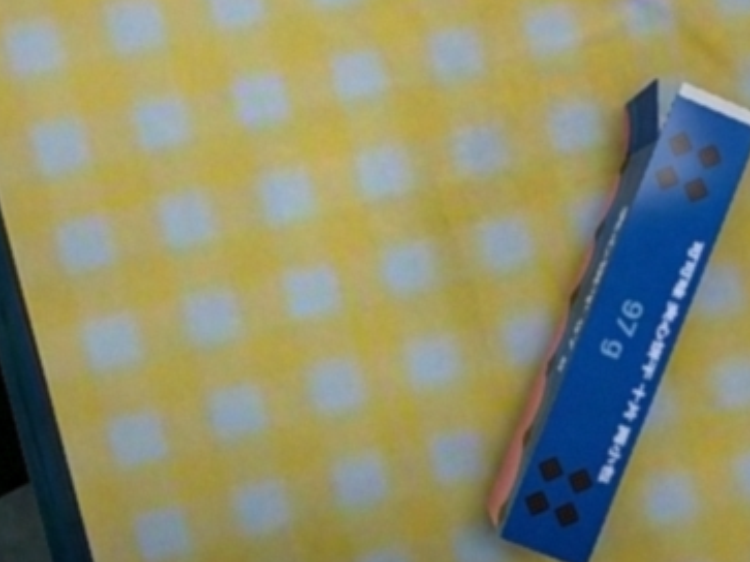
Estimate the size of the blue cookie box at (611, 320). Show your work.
True size ≈ 24.3 cm
Edges: (522, 545), (703, 91)
Apparent size = √((703 - 522)² + (545 - 91)²) = 489 px
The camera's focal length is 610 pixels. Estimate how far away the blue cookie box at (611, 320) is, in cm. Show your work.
Distance = focal length · true size / apparent size = 610 · 24.3 / 489 = 30.3 cm
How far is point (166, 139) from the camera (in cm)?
33.7
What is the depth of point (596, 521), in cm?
30.2
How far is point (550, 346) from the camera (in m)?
0.345
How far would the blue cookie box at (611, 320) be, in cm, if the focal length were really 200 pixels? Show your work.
Distance = focal length · true size / apparent size = 200 · 24.3 / 489 = 9.9 cm
